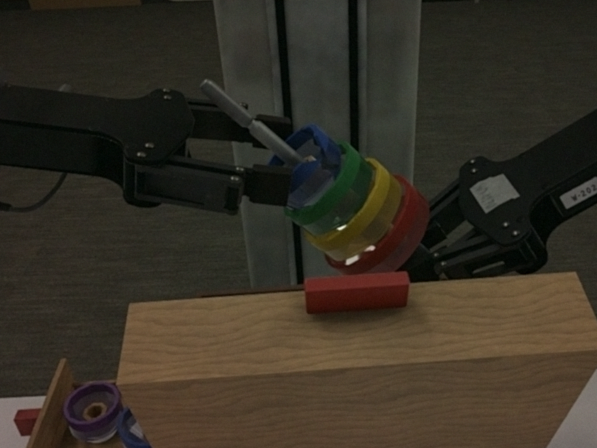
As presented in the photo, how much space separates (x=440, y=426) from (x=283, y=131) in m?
0.178

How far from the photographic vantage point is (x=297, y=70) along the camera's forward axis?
0.678 meters

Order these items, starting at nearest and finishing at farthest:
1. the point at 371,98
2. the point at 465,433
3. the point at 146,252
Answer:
the point at 465,433, the point at 371,98, the point at 146,252

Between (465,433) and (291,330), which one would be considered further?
(465,433)

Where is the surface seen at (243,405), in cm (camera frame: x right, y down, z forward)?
(-2.4, 7.9, 26.7)

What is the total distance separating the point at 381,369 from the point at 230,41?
502 mm

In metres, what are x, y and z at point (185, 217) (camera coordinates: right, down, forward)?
(-0.405, -0.022, 2.225)

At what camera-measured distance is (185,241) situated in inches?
82.50

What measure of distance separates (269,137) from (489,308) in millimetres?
139

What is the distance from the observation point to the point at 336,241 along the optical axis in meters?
0.327

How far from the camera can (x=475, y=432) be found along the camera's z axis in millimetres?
302

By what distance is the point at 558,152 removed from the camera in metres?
0.338

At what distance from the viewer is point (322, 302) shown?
260 mm

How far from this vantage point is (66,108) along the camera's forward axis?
311mm

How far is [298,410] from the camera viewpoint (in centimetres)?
27.4

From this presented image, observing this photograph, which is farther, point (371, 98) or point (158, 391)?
point (371, 98)

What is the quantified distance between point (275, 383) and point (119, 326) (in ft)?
5.242
